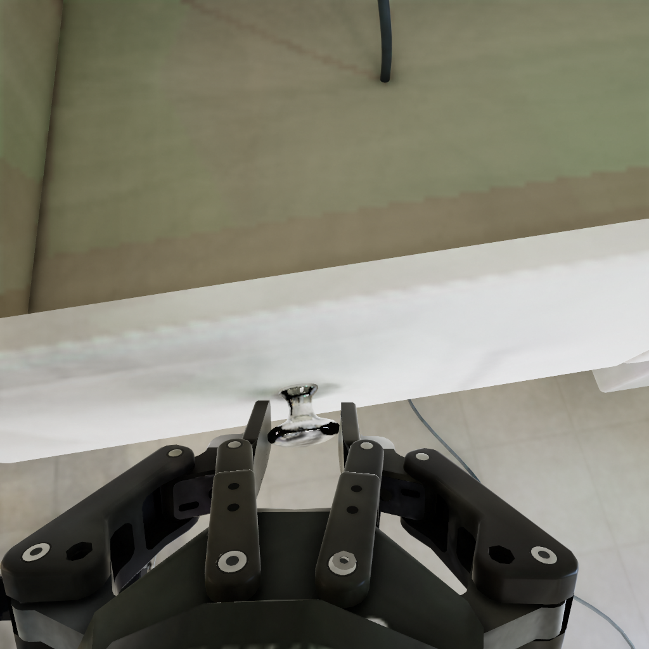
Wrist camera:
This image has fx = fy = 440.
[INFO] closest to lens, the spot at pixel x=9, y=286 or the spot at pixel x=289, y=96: The spot at pixel x=9, y=286
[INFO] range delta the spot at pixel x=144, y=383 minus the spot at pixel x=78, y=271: -0.115 m
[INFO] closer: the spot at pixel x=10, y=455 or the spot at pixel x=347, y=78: The spot at pixel x=10, y=455
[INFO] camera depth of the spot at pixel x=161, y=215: 0.286 m
